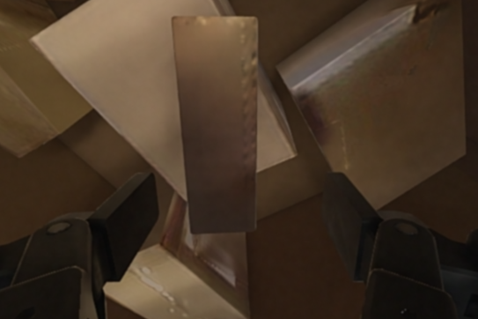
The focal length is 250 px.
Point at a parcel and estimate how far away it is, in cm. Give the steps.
Location: (228, 171)
Edges: (214, 16), (214, 233)
Span in the image = 233 - 16 = 217 px
Physical span ≈ 12.9 cm
Distance = focal length * physical span / span in the image = 250 * 12.9 / 217 = 14.9 cm
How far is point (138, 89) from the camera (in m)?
0.226
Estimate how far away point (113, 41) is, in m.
0.204
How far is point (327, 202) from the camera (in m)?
0.100
